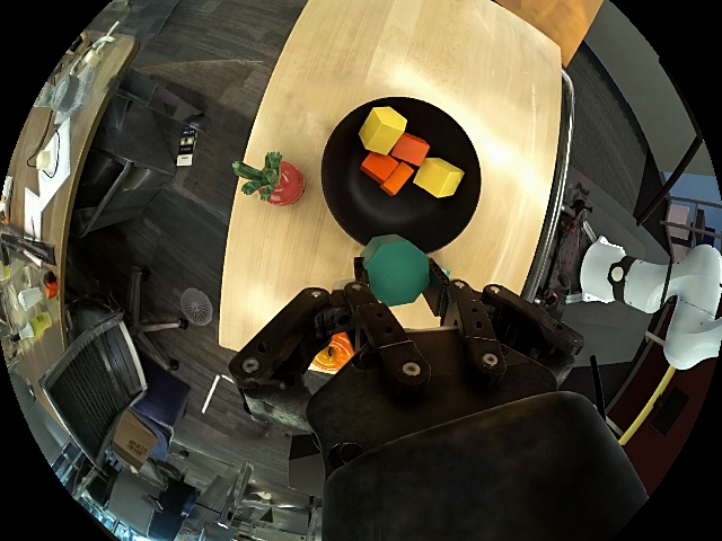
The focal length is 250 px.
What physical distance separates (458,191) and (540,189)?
0.579 feet

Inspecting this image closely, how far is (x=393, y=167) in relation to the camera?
26.1 centimetres

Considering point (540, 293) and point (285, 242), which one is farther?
point (540, 293)

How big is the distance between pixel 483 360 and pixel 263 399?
0.069 meters

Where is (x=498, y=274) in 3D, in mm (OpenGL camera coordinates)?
(208, -6, -346)

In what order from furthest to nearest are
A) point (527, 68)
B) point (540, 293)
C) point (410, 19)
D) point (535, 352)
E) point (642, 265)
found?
point (540, 293), point (642, 265), point (527, 68), point (410, 19), point (535, 352)

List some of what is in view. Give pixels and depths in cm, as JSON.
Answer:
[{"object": "red radish", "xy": [283, 189], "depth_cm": 24.2}, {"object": "red block", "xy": [376, 168], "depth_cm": 26.0}, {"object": "orange block", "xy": [388, 187], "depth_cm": 27.1}, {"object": "green block", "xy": [392, 266], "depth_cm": 14.0}, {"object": "yellow block", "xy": [438, 180], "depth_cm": 25.6}]

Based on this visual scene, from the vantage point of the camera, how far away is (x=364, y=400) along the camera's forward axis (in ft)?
0.204

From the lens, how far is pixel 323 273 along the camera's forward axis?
1.060 feet

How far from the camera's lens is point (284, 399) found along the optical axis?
0.225ft

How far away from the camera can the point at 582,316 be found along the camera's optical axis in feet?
1.810

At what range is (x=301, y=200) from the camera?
29.7cm

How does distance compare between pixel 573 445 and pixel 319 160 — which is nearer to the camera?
pixel 573 445

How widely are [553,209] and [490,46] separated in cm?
29.9

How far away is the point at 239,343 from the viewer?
339 millimetres

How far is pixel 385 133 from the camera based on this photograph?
223 mm

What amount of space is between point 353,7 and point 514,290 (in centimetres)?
50.6

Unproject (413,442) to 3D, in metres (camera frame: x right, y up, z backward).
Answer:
(0.008, -0.027, -0.033)
